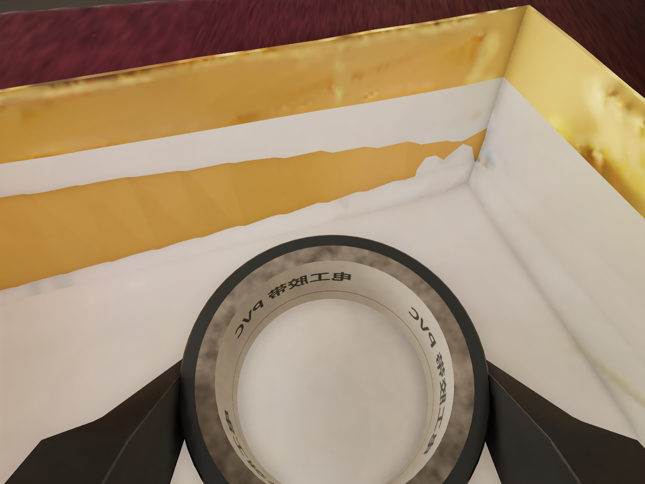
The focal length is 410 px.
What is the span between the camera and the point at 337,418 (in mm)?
104

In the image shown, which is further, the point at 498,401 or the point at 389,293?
the point at 389,293

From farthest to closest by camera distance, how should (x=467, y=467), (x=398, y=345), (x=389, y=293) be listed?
1. (x=398, y=345)
2. (x=389, y=293)
3. (x=467, y=467)

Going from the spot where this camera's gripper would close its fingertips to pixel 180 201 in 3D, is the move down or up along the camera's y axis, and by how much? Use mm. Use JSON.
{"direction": "up", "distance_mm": 38}

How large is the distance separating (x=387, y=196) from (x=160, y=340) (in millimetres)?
86

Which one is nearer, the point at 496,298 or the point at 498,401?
the point at 498,401

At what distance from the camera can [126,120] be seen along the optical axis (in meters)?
0.115

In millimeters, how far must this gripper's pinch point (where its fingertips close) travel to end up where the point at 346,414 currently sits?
23

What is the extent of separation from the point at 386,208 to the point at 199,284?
0.067m

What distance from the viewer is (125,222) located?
0.129 meters

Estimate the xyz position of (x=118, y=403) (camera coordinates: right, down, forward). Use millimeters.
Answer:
(-53, 42, 106)

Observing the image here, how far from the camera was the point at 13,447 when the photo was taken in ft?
0.329

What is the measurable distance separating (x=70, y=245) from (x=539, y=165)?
14.5 centimetres

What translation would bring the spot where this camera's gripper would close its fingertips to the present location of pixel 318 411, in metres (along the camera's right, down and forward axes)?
(-0.003, 0.018, 0.013)

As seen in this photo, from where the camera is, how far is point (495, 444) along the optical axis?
7.3 cm

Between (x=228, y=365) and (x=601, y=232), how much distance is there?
9.9 centimetres

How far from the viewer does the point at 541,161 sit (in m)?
0.122

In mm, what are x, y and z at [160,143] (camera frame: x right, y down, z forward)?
(-48, -29, 122)

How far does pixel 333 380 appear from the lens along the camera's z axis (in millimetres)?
110

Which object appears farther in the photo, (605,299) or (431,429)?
(605,299)

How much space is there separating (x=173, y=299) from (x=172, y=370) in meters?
0.049

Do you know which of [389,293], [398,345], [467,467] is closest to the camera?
[467,467]

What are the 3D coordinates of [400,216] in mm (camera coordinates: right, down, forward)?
(27, -9, 142)

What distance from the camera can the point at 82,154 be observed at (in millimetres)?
119

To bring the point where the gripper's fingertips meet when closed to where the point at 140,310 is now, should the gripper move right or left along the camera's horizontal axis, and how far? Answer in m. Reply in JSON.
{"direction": "left", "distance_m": 0.056}

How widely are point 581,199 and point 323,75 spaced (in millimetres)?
79

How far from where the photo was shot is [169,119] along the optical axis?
11.7cm
